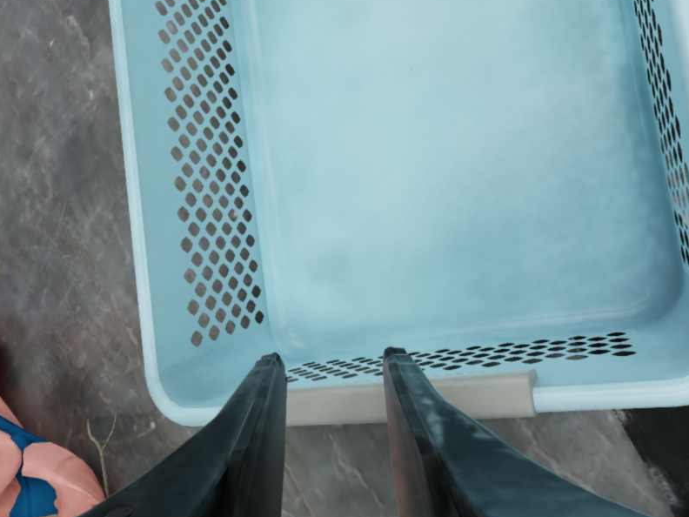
**Question:** Tell me the distance from the viewpoint to the light blue plastic basket at column 421, row 201. Give it in millimetres.
**Answer:** 274 mm.

**Question:** How far is the point at column 512, row 385 from where the picture was taken? Give it in millimetres.
**Answer:** 164 mm.

**Question:** Where along the depth axis is the point at column 105, row 485, counting from the camera? Give it in millimetres.
**Answer:** 85 mm.

**Question:** Quick one: depth of the point at column 276, row 106? Give it in millimetres.
**Answer:** 316 mm.

**Question:** Would the point at column 551, row 63 be more than 99 mm from the camera in this shot?
**Answer:** Yes.

**Question:** Give me the depth of the point at column 388, row 7. Give it in millimetres.
**Answer:** 285 mm.

**Question:** Along the viewing direction, how far away is the point at column 96, row 365? Give it in millimetres.
**Answer:** 373 mm.

**Question:** depth from camera for the point at column 214, row 36
Give it in millimetres.
**Answer:** 342 mm.

